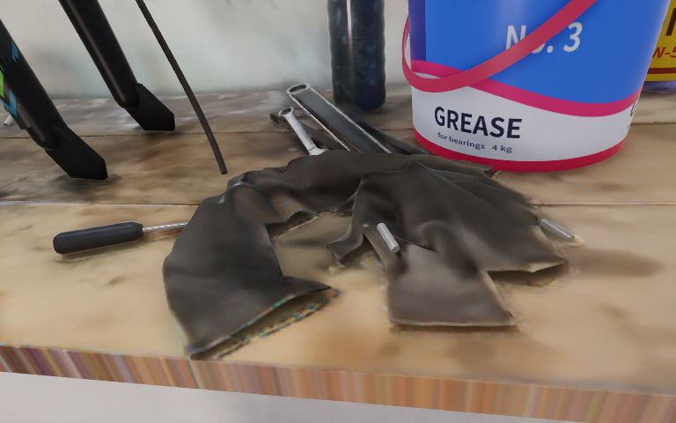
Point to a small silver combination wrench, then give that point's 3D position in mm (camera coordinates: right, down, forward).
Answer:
(295, 123), at (-42, -86, 435)

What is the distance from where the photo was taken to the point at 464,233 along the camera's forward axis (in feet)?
0.831

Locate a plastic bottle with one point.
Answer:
(356, 45)

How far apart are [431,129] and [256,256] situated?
7.49 inches

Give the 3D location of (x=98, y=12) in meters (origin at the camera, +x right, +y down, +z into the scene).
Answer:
(-0.234, -0.193, 0.433)

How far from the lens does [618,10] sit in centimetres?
27.5

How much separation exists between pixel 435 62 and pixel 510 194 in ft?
0.382

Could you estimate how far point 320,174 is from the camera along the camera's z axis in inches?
12.83

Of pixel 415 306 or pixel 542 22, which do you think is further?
pixel 542 22

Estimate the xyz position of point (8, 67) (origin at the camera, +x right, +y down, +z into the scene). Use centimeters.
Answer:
(-25.8, -11.3, 34.9)

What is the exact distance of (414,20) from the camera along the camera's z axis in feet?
1.147

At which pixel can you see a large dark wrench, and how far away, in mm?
(365, 144), 386 mm

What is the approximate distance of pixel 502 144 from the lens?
13.09 inches

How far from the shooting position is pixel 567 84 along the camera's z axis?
29.9 cm

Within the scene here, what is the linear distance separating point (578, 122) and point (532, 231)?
0.350ft

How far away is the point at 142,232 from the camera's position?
301mm

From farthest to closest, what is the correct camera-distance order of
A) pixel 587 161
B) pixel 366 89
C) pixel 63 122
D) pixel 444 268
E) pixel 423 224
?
pixel 366 89 > pixel 63 122 > pixel 587 161 > pixel 423 224 > pixel 444 268

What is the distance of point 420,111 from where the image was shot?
381mm

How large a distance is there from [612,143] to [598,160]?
0.016 metres

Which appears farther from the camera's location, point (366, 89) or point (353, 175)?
point (366, 89)
